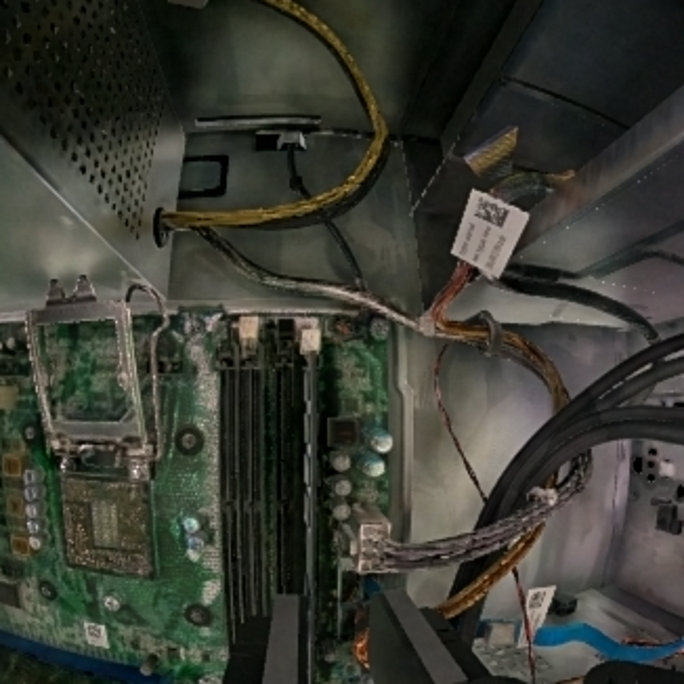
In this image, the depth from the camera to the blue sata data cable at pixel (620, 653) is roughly 8.5 cm.
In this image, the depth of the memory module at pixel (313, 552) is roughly 10.2 cm.
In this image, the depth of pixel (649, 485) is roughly 15.4 cm.
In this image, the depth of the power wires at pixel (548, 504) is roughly 9.1 cm.
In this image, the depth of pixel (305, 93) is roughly 14.8 cm.
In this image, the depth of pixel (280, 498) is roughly 13.0 cm.
